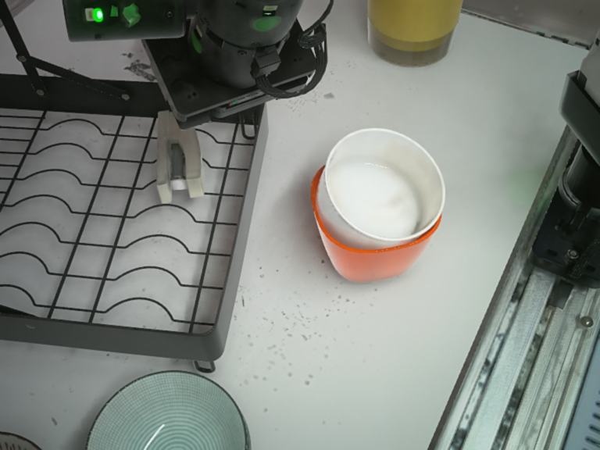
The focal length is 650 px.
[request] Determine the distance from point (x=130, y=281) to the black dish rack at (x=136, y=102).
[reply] about 204 millimeters
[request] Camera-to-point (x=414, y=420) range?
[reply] about 536 millimeters
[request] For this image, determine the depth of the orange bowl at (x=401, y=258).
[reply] about 565 millimeters
